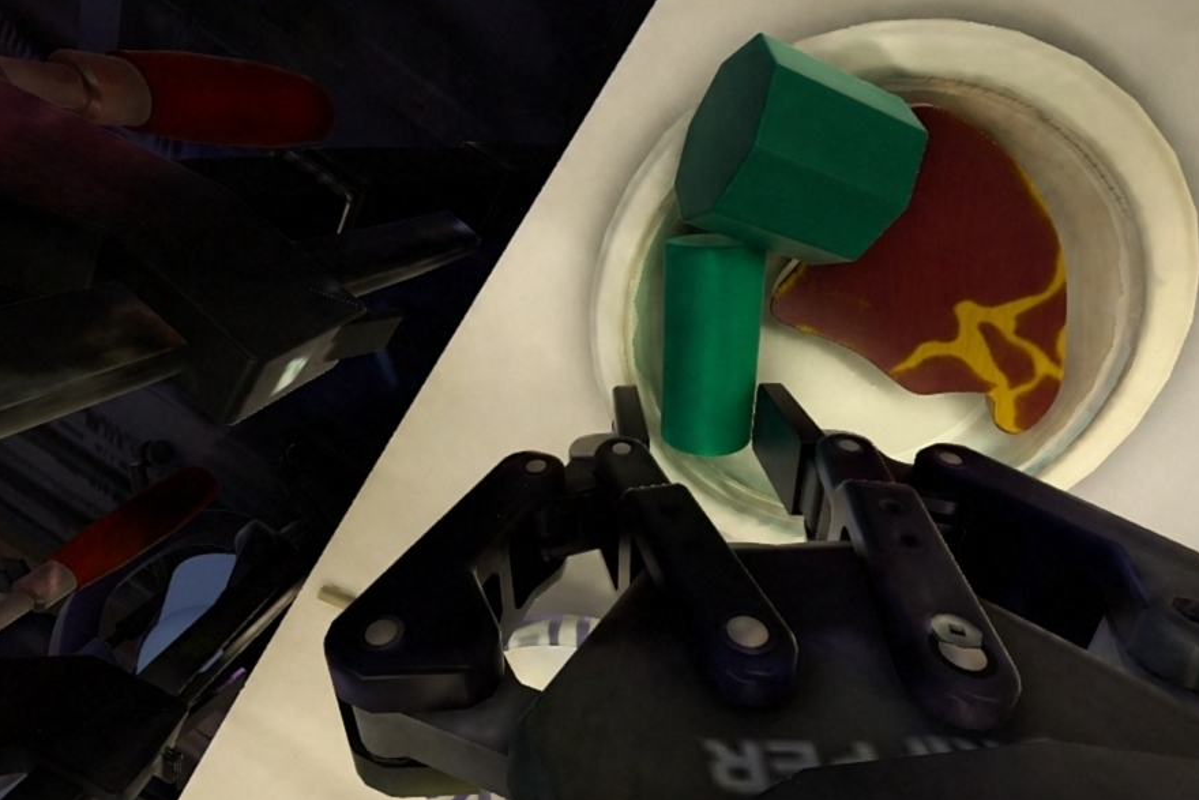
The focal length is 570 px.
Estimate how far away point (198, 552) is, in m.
1.517
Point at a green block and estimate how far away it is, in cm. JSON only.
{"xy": [726, 311], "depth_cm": 14.9}
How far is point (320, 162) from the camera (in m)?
0.329
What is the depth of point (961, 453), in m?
0.118
